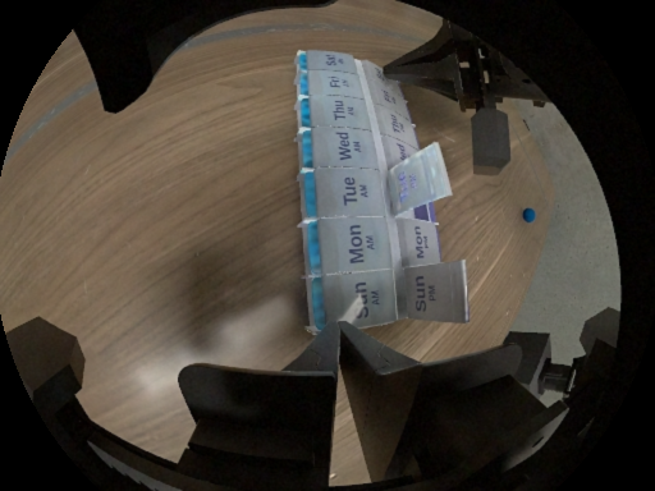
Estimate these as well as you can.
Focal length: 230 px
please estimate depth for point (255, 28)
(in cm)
16.2 centimetres

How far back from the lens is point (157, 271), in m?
0.110 metres

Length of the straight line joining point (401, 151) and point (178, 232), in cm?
16.1 centimetres

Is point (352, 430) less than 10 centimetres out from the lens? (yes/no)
no

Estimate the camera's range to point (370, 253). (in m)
0.131 metres

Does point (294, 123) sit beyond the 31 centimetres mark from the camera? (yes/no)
no

